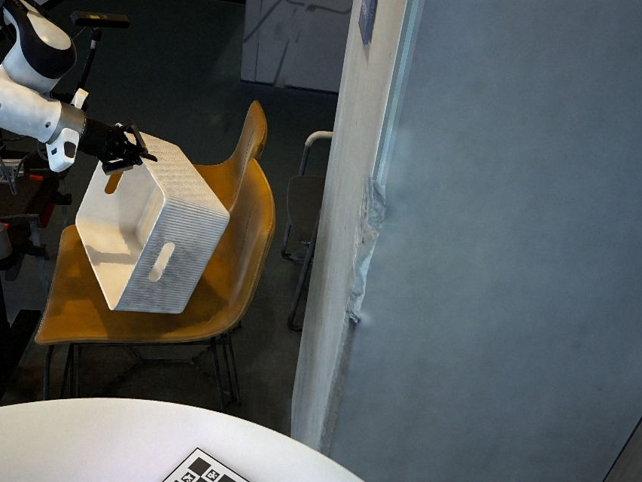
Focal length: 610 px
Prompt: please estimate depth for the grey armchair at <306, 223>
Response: 7.8 ft

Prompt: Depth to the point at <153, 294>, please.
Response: 4.4 ft

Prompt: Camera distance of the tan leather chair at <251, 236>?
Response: 4.7 ft

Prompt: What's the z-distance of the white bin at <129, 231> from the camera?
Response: 5.4 ft

